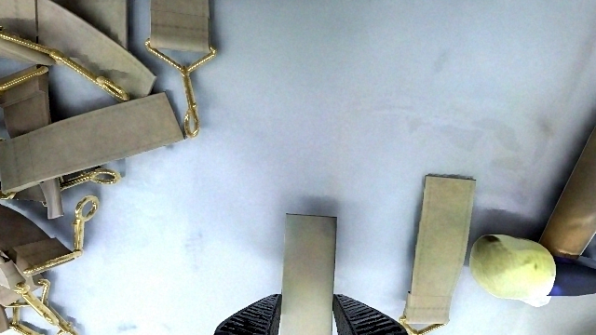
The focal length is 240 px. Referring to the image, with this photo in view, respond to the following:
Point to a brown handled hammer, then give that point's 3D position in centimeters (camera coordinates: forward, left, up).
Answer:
(551,276), at (14.3, -15.2, -6.6)

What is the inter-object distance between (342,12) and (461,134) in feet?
0.37

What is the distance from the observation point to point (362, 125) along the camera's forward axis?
16.5 cm

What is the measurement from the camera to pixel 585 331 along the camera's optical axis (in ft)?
0.60

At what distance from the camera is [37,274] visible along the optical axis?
18.9 cm

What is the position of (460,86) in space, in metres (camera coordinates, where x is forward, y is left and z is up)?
(0.158, -0.107, 0.054)

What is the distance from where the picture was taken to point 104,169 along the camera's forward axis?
6.49 inches

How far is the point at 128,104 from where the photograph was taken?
15.6 centimetres

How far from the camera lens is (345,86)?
0.528 ft

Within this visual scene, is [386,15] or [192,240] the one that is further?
[192,240]

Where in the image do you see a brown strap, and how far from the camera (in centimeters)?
[14, 232], 16.6 centimeters

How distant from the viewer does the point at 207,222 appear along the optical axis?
0.596ft

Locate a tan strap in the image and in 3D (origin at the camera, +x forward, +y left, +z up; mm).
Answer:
[317,233], at (158, -13, -43)

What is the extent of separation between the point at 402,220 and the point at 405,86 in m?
0.09

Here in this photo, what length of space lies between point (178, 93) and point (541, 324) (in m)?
0.32

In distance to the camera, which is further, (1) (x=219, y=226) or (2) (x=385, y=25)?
(1) (x=219, y=226)

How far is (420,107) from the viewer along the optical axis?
6.34 inches

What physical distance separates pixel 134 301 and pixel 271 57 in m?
0.22

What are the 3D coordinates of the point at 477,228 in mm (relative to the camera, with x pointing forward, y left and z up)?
(173, -129, -44)
